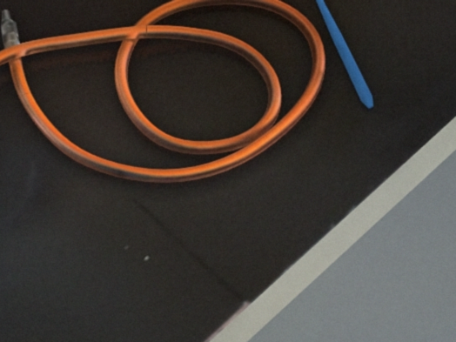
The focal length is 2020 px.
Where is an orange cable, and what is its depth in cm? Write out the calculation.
Location: (251, 137)
Endpoints: (20, 99), (321, 82)
Size in the image = √((321 - 20)² + (99 - 82)²) = 301 px
True size ≈ 20.9 cm
Depth = focal length × true size / size in the image = 2020 × 20.9 / 301 = 140.3 cm
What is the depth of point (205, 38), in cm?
140.1
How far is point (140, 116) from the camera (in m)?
1.38
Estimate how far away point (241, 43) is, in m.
1.40
